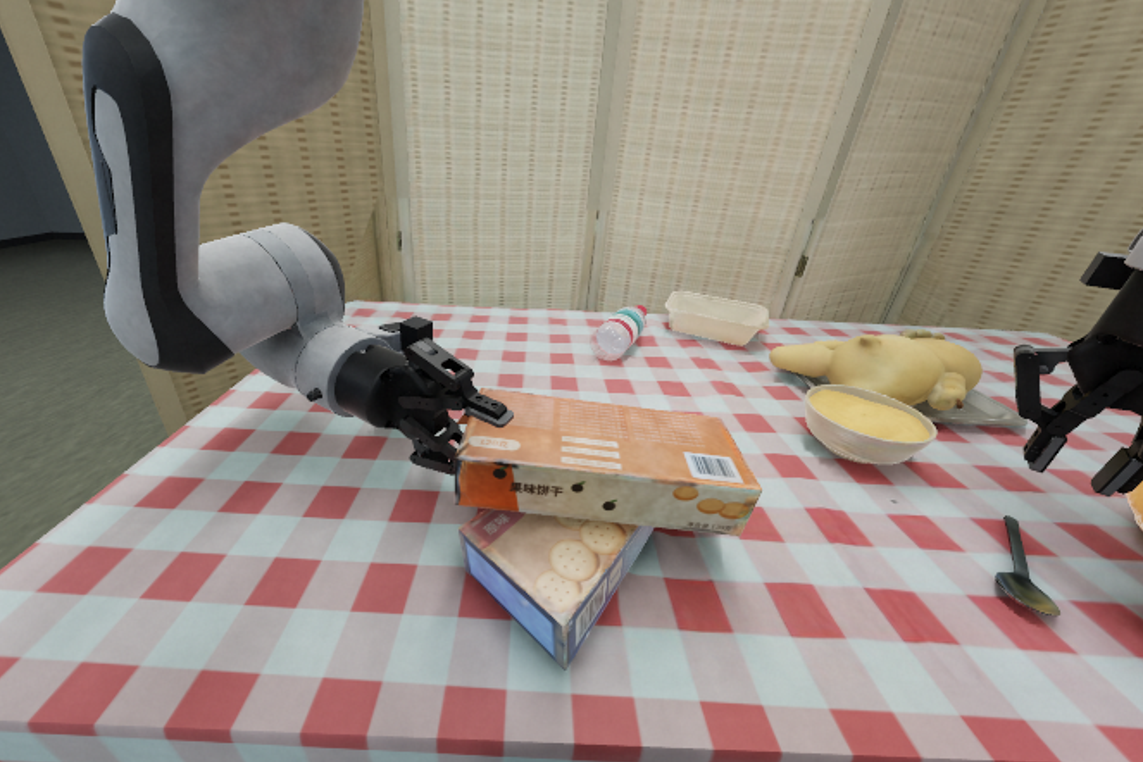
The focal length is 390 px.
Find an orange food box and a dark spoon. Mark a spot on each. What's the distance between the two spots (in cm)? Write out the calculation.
Orange food box: pixel (607, 483), depth ≈ 28.7 cm
Dark spoon: pixel (1031, 597), depth ≈ 31.6 cm
Offset in the image plane ≈ 36.0 cm
Depth offset = 31.6 − 28.7 = 2.9 cm
Total distance = √(offset in the image plane² + depth offset²) = √(36.0² + 2.9²) = 36.1 cm
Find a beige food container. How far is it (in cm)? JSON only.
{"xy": [716, 324], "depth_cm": 73.1}
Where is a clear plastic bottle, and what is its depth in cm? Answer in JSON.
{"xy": [604, 343], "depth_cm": 65.5}
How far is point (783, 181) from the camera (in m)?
0.861
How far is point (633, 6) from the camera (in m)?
0.789
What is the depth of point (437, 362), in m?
0.333
